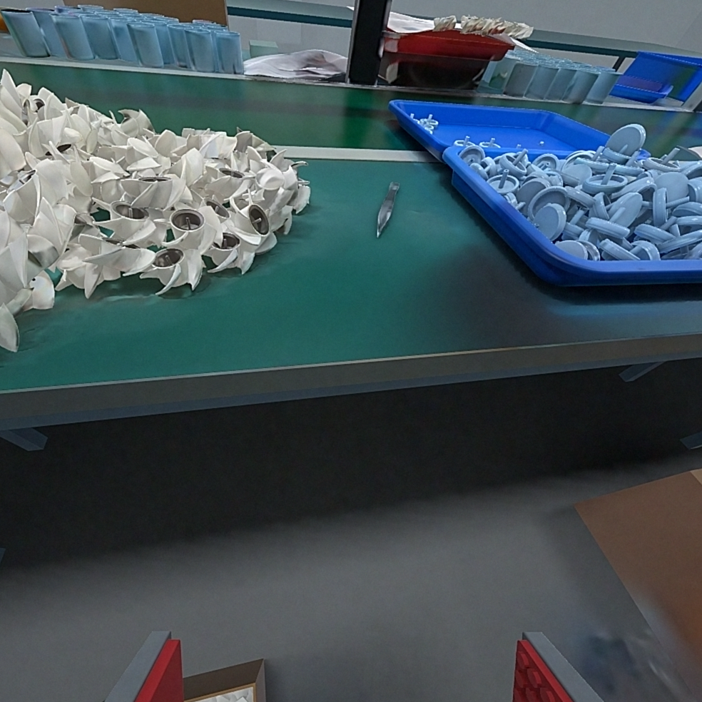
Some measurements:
Operator: Estimate the straight-line distance from the gripper tips to the rotor at pixel <272, 182>. (in millimeters) Tell me briefly.
Robot: Approximately 280 mm.
Operator: End effector frame, image vertical: up or down toward the spot at pixel <190, 195>? Tell me briefly.
Robot: In the picture, up.
Operator: How far do I shift left or right to line up with the spot at pixel <190, 195>, in millimeters? Tell me briefly.
Robot: 106 mm to the left, more or less.
Operator: How far to the side of the end effector does the spot at pixel <128, 319> lie, in millimeters? Answer in a sentence.
Robot: I'd say 134 mm to the left.
Operator: What's the forward offset of the spot at pixel <190, 195> from the fingertips along the tool axis, in millimeters? Tell me briefly.
Robot: 159 mm along the approach axis.
Operator: on the wrist cam picture how far up or down is the spot at pixel <128, 319> from where the fingers aim
(in millimeters) Answer in a sentence.
Robot: Move 105 mm up.
Operator: In the approach direction, what's the distance between the fingertips and the spot at pixel <128, 319>, in millimeters? Answer in a sentence.
Robot: The spot at pixel <128, 319> is 117 mm ahead.
